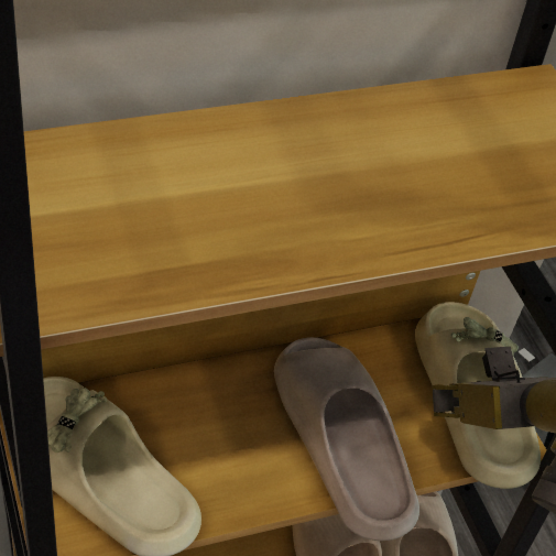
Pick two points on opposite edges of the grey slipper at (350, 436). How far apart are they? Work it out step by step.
Actual span ≈ 9.6 cm
Edge pixels: (311, 457), (390, 416)
Span in the image = √((390 - 311)² + (457 - 416)²) = 89 px
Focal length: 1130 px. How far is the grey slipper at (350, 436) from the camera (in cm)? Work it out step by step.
Distance from the camera = focal length · actual span / span in the image = 1130 · 9.6 / 89 = 121.9 cm
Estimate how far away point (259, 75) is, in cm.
110.2
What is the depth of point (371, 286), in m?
0.928
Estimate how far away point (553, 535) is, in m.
2.013
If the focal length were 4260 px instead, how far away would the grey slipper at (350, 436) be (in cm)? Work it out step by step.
Distance from the camera = focal length · actual span / span in the image = 4260 · 9.6 / 89 = 459.5 cm
